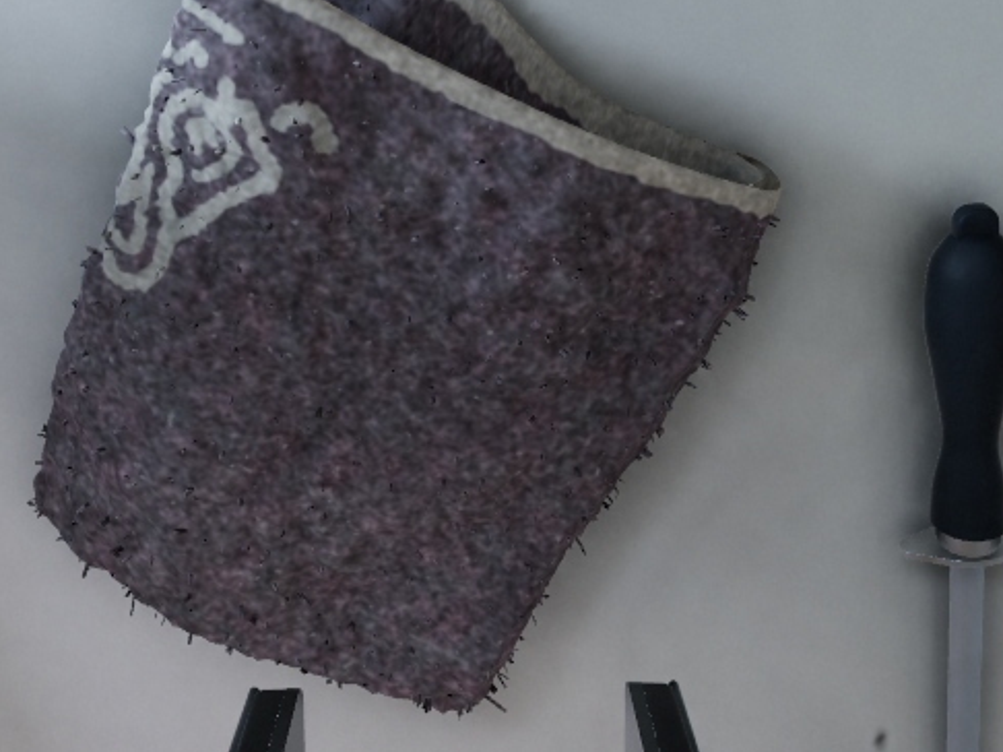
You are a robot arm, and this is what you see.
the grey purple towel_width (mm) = 151
